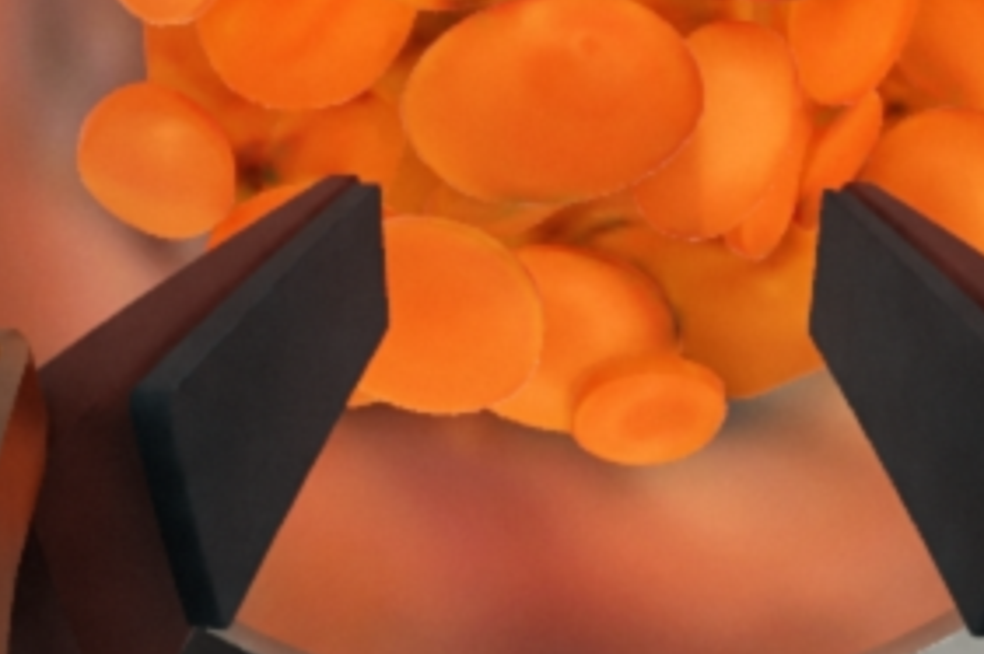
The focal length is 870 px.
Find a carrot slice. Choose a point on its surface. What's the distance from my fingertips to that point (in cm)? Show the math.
Where the fingertips would meet: at (600, 249), depth ~ 11.0 cm
Carrot slice: at (565, 113), depth ~ 12.5 cm
Forward = object depth - fingertip depth = 12.5 - 11.0 = 1.5 cm
Right of the fingertips ~ -0.5 cm
Down from the fingertips ~ -2.2 cm
Total distance = sqrt(forward**2 + right**2 + down**2) = sqrt(1.5**2 + (-0.5)**2 + (-2.2)**2) = 2.7 cm
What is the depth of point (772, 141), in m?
0.134
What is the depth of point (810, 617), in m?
0.145
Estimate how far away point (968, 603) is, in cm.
5.8
